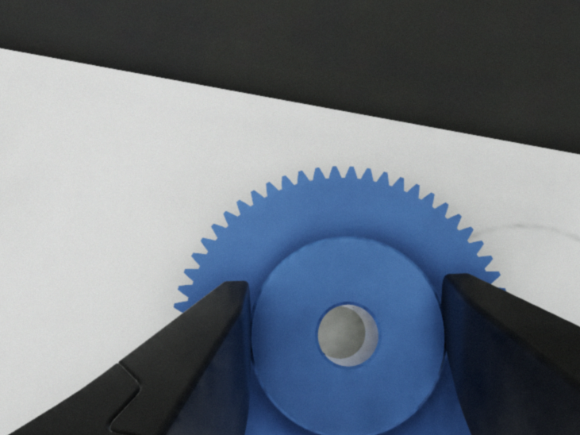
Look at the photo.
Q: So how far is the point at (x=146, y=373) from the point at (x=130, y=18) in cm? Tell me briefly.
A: ~12.5 centimeters
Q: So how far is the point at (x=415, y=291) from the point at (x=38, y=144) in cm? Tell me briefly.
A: ~10.2 centimeters
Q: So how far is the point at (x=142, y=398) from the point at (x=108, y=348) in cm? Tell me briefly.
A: ~9.2 centimeters
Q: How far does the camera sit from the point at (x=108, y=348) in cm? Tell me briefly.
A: Roughly 15.3 centimeters.
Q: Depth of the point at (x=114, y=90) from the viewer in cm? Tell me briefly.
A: Depth: 16.3 centimeters.
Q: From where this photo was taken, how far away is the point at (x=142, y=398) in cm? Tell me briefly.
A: Somewhere near 6.7 centimeters.
